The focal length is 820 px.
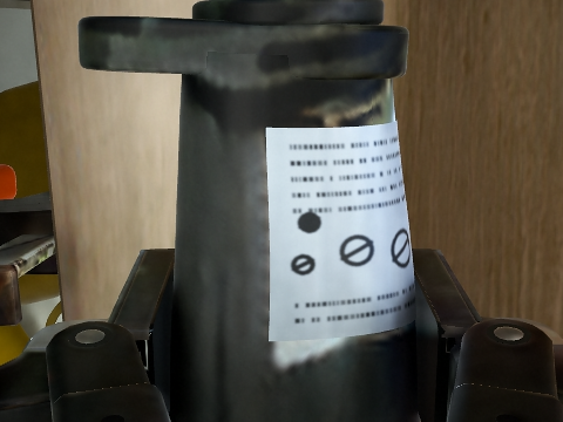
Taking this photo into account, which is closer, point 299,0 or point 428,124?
point 299,0

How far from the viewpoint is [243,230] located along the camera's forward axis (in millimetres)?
124

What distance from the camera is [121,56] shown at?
12.5cm

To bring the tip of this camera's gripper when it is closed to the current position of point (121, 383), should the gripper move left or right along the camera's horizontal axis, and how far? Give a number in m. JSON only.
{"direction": "left", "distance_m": 0.021}

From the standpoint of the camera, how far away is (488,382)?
0.324 ft

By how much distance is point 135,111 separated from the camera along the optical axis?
24.4 centimetres

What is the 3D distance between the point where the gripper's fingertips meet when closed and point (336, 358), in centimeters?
3.3

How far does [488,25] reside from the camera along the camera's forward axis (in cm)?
22.5

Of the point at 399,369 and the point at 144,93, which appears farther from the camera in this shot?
the point at 144,93

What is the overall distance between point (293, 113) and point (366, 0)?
0.067ft

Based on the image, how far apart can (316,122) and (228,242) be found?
23mm

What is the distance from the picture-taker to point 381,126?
5.01 inches

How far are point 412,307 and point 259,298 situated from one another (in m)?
0.03

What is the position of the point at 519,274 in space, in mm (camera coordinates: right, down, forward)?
(69, 19, 238)

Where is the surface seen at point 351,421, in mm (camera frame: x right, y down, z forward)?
(11, 33, 130)

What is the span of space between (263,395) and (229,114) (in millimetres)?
44

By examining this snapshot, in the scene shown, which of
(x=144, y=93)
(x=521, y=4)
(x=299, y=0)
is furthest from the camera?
(x=144, y=93)

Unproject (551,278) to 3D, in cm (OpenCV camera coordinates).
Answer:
(7.8, 1.9, 23.7)

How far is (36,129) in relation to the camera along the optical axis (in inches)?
29.14

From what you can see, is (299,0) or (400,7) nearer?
(299,0)

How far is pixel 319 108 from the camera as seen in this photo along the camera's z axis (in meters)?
0.12

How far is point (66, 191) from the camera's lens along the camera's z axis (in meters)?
0.25

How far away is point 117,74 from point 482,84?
0.347 feet

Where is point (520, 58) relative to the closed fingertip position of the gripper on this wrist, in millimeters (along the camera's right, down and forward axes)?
(64, -57, 66)

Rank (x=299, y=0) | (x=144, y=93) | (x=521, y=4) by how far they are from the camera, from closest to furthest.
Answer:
(x=299, y=0)
(x=521, y=4)
(x=144, y=93)

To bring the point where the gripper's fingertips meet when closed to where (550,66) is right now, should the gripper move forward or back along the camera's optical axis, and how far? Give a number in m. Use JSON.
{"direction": "forward", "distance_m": 0.065}
